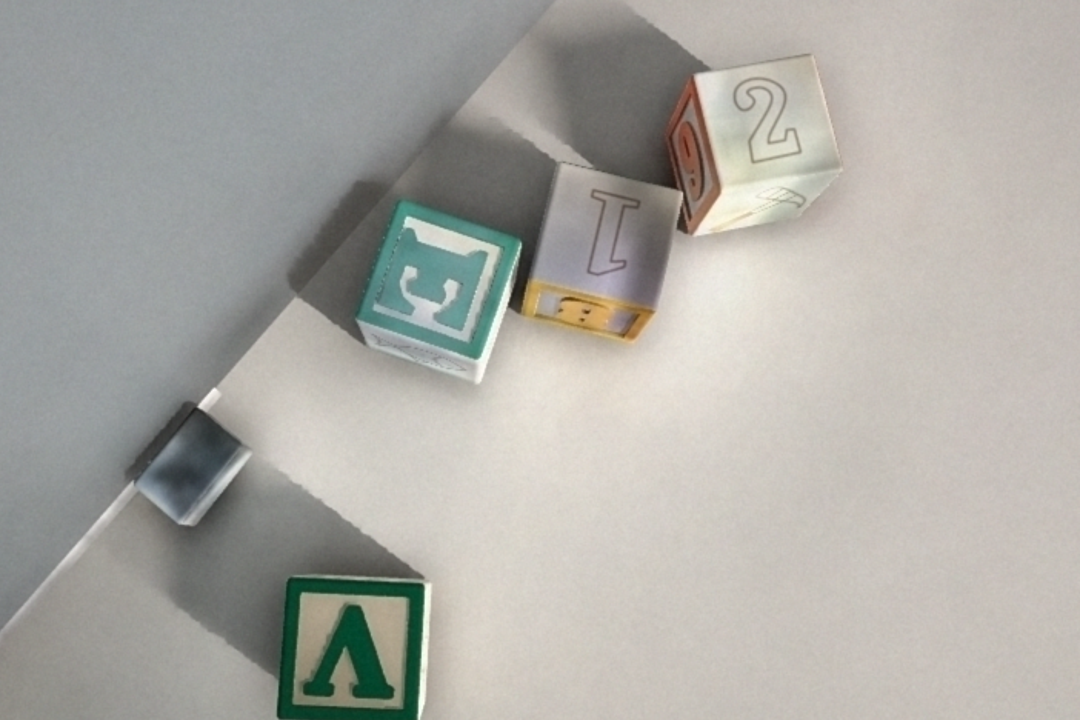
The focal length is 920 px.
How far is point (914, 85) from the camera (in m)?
0.248
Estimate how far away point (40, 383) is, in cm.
16.0
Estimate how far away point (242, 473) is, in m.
0.230
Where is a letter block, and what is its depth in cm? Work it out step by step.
Location: (366, 674)
Edge pixels: (281, 646), (427, 653)
Size in pixels = √((427 - 281)² + (653 - 646)²) = 146 px
Real size ≈ 3.1 cm
Distance = focal length · real size / size in pixels = 920 · 3.1 / 146 = 19.5 cm
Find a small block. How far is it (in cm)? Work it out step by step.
Location: (188, 490)
Edge pixels: (160, 508), (226, 427)
Size in pixels = √((226 - 160)² + (508 - 427)²) = 104 px
Real size ≈ 2.4 cm
Distance = focal length · real size / size in pixels = 920 · 2.4 / 104 = 21.2 cm
